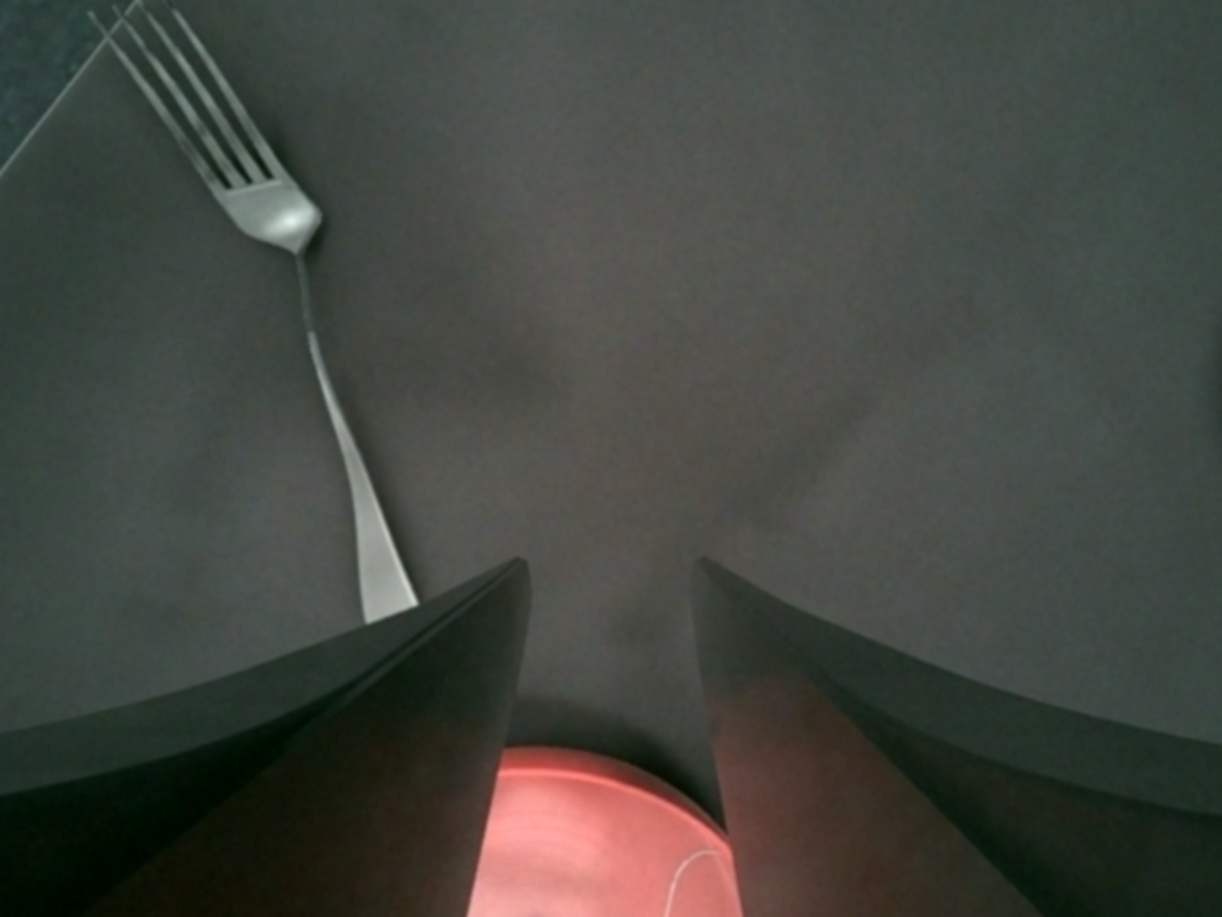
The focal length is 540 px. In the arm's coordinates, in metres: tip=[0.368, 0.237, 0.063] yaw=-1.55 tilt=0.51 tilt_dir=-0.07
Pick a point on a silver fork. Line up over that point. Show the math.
Silver fork: at (285, 212)
Where the gripper would land: (603, 482)
Error right in the picture: about -0.091 m
Error up in the picture: about 0.082 m
Picture right, in the arm's axes = (cos(yaw), sin(yaw)) = (cos(-1.55), sin(-1.55)) = (0.021, -1.000)
Picture up, in the arm's axes = (-sin(yaw), cos(yaw)) = (1.000, 0.021)
Move = error right * picture right + error up * picture up = -0.091 * (0.021, -1.000) + 0.082 * (1.000, 0.021) = (0.080, 0.093) m
Goal = tip + move = (0.368, 0.237) + (0.080, 0.093) = (0.448, 0.330) m
Distance to move = sqrt(0.080^2 + 0.093^2) = 0.123 m
Lined up before the move (within 0.02 m)? 0.123 >= 0.02, so no
